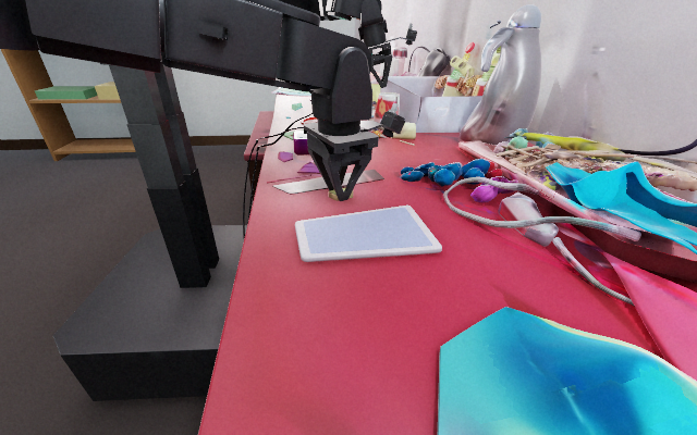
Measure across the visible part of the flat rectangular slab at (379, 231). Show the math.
Physical size ≈ 16.1 cm
Opposite edges: (297, 238), (429, 228)
Size in the image = √((429 - 297)² + (238 - 228)²) = 132 px
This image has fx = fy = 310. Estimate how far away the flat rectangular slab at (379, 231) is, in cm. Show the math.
Depth = focal length · physical size / size in the image = 310 · 16.1 / 132 = 37.8 cm
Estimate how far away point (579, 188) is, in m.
0.354
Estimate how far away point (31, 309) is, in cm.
120.2
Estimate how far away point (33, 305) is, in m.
1.221
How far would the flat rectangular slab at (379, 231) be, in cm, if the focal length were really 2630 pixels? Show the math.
Depth = focal length · physical size / size in the image = 2630 · 16.1 / 132 = 320.8 cm
